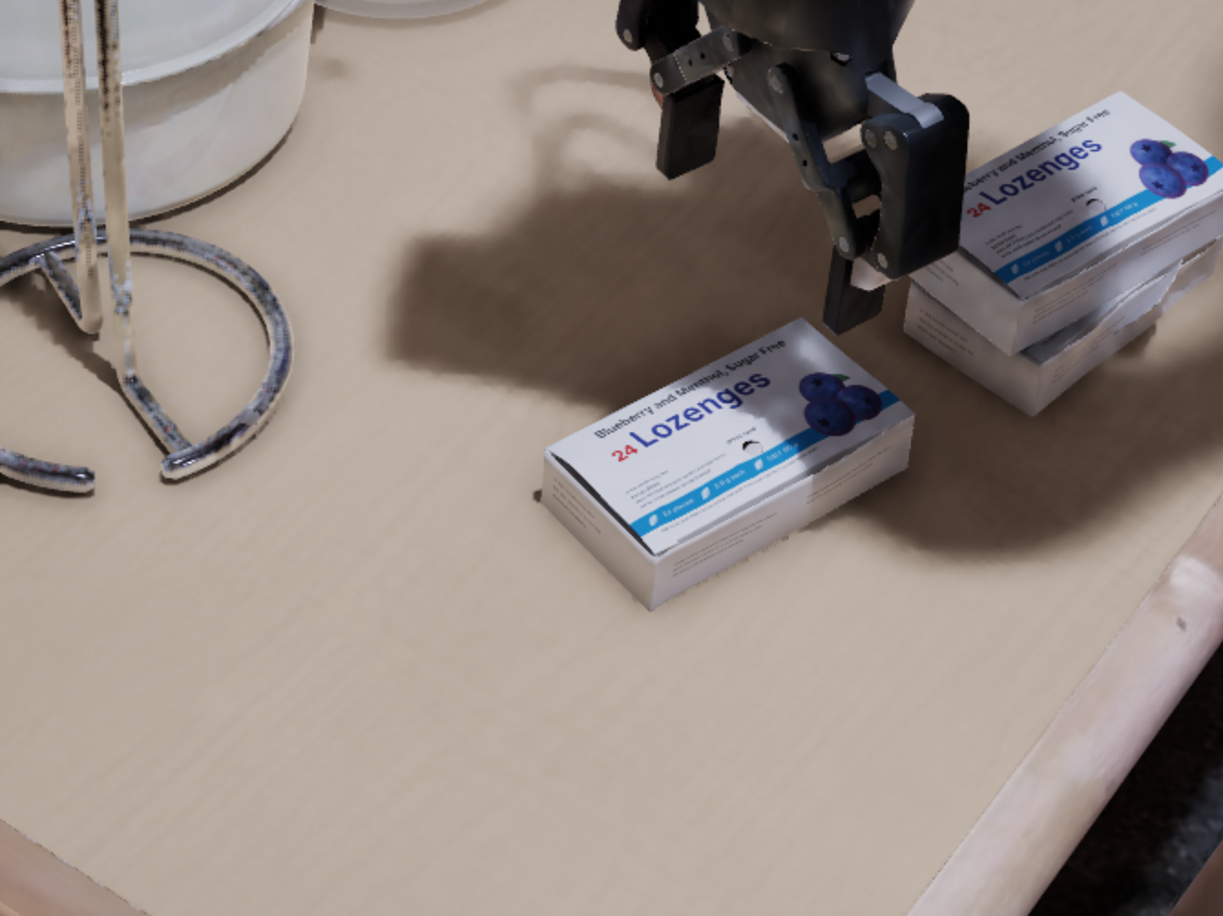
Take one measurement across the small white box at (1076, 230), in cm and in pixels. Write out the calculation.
Real size ≈ 7.1 cm
Edge pixels: (1024, 142), (1115, 297)
Size in pixels = √((1115 - 1024)² + (297 - 142)²) = 180 px
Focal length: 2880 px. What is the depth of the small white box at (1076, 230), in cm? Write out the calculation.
Depth = focal length · real size / size in pixels = 2880 · 7.1 / 180 = 113.6 cm
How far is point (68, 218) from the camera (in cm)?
112.0
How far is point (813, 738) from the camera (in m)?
0.966
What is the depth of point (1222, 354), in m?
1.121
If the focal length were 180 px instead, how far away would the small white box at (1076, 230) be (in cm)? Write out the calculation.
Depth = focal length · real size / size in pixels = 180 · 7.1 / 180 = 7.1 cm
